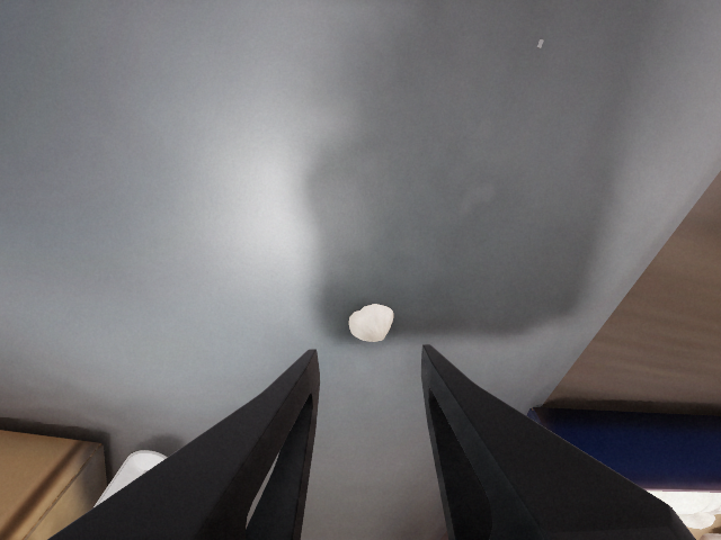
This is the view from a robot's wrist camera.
how far apart the spot at pixel 692,180 and the small white seashell at 381,318
Options: 35 centimetres | 12 centimetres | 7 centimetres | 21 centimetres
=> 12 centimetres
Please tell me the depth of the small white seashell at 381,318 as seen from the camera.
Options: 8 centimetres | 13 centimetres
=> 13 centimetres
Tell me the distance from the viewpoint to the spot at pixel 152,213.
Options: 5 centimetres | 3 centimetres | 7 centimetres | 12 centimetres
=> 12 centimetres
Quick one: depth of the spot at pixel 465,316?
Options: 3 centimetres | 14 centimetres | 7 centimetres | 28 centimetres
=> 14 centimetres
How far is the spot at pixel 554,84 from where the picture was taken?
Options: 21 centimetres | 45 centimetres | 10 centimetres | 98 centimetres
=> 10 centimetres
How far into the scene is the spot at pixel 79,495, counting from the camera?
Options: 4 centimetres | 2 centimetres | 9 centimetres | 17 centimetres
=> 17 centimetres
Tell me which of the spot at pixel 86,332 and the spot at pixel 692,180 sits nearer to the lens.
Options: the spot at pixel 692,180 | the spot at pixel 86,332
=> the spot at pixel 692,180
The spot at pixel 414,215 is how far from the camera?
Options: 12 centimetres | 20 centimetres
=> 12 centimetres
